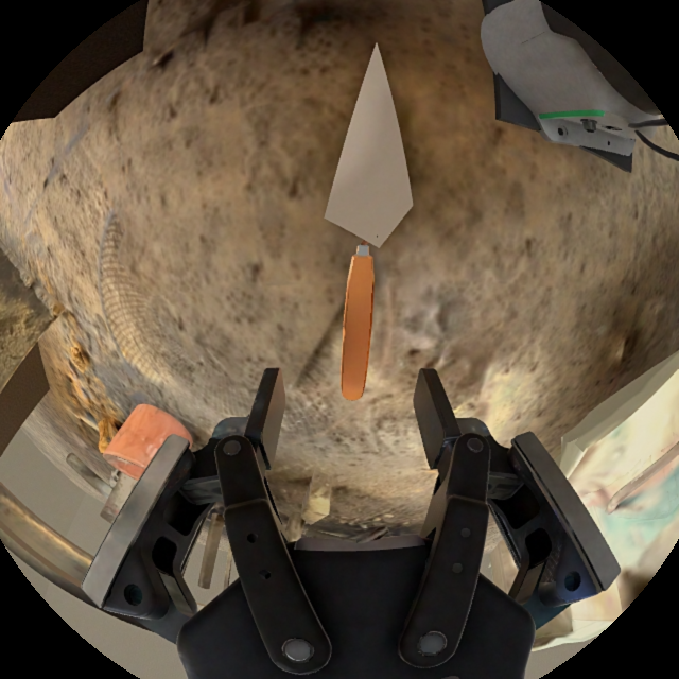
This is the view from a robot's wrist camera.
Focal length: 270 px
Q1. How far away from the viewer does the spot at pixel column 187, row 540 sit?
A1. The camera is 2.4 inches from the spot at pixel column 187, row 540.

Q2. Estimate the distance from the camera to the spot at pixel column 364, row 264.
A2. Maybe 9.3 inches.

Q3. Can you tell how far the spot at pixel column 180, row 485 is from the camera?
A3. I'd estimate 2.4 inches.

